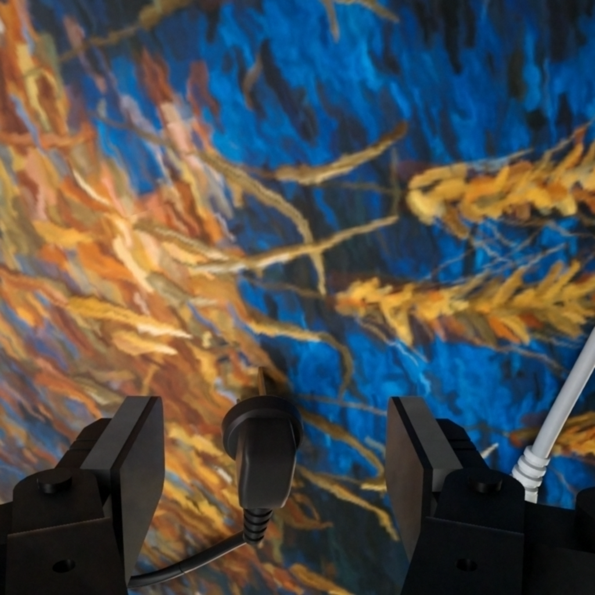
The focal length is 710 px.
You're looking through the wrist camera. How would you move to aim straight at the black power cord plug at (x=261, y=446) in centimetres? Digits only. Use signs: + is right and down.
=> [-0.7, +4.8]
Is the separation between the black power cord at (x=134, y=580) and the tool tip below 10cm?
=> no
How far are the tips of the gripper jaws from the light grey power cable at (x=548, y=434) in centimetres? Digits only.
=> 18.4
vertical offset of point (x=64, y=72) from the tool axis in the gripper's frame in centimetres? Digits only. Use signs: + is down.
=> -8.6
How far is point (x=222, y=432) from the end of the gripper fingers in centimetres? Digits only.
=> 13.0
